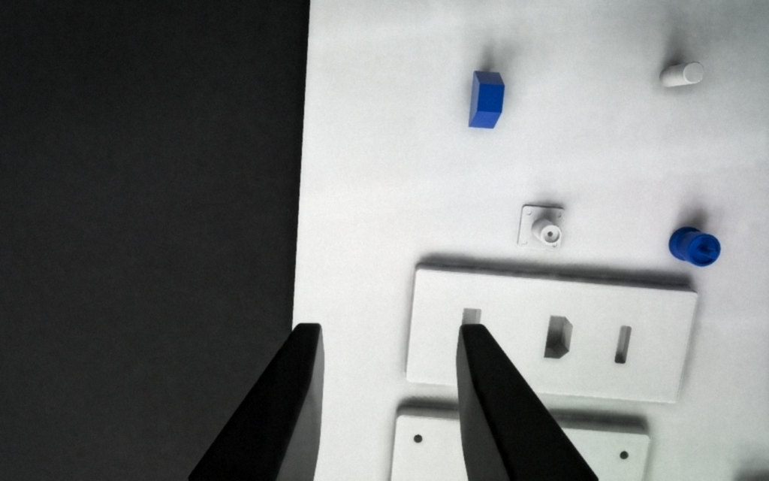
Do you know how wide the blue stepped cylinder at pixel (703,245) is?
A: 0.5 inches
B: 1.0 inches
A
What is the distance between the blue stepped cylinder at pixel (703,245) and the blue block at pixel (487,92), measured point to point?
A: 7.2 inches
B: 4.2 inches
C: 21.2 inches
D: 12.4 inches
B
